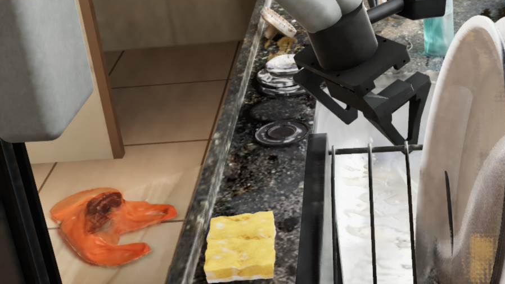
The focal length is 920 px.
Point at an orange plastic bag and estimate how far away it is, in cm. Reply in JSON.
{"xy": [81, 219], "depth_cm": 271.7}
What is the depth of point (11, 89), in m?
1.180
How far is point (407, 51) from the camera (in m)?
0.818
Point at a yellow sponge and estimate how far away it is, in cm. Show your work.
Pixel: (245, 246)
Edges: (206, 249), (273, 244)
Span in the image = √((273 − 206)² + (249 − 244)²) = 67 px
Actual span ≈ 7.1 cm
Depth = focal length × actual span / span in the image = 920 × 7.1 / 67 = 97.5 cm
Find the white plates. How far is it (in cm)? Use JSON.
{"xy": [481, 87], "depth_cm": 59.1}
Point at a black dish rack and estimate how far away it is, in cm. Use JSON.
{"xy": [315, 236], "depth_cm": 56.4}
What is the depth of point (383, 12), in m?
0.846
